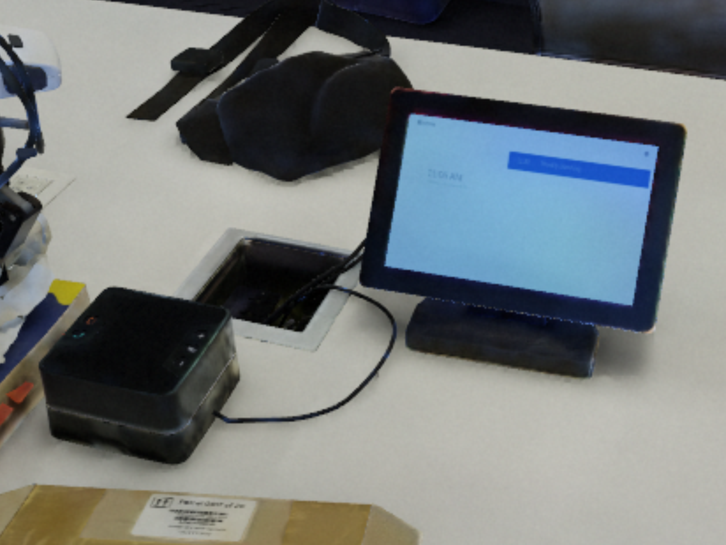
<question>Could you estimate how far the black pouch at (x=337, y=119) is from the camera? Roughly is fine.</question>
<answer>about 1.30 meters</answer>
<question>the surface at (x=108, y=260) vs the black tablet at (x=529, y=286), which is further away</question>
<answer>the surface at (x=108, y=260)</answer>
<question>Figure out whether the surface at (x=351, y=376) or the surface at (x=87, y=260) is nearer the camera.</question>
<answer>the surface at (x=351, y=376)</answer>
